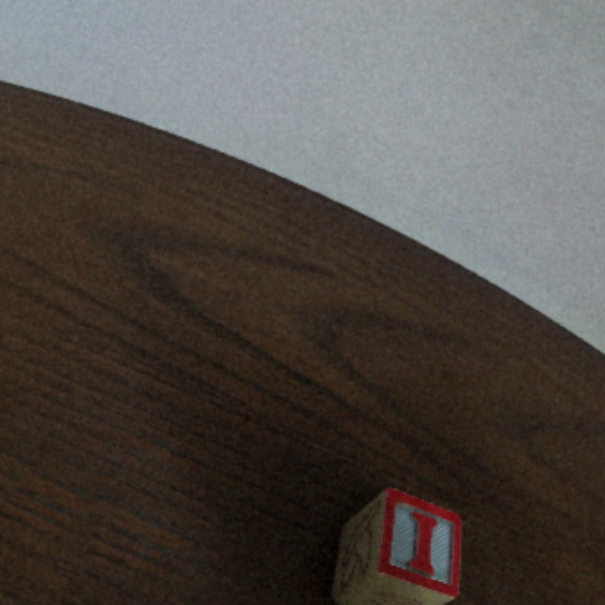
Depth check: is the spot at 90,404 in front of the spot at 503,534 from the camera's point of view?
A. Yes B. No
A. Yes
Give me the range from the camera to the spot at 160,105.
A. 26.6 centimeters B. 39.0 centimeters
B. 39.0 centimeters
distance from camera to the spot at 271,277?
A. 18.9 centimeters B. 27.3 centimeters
B. 27.3 centimeters
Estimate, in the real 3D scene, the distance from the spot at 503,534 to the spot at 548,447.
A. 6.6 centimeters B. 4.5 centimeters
A. 6.6 centimeters
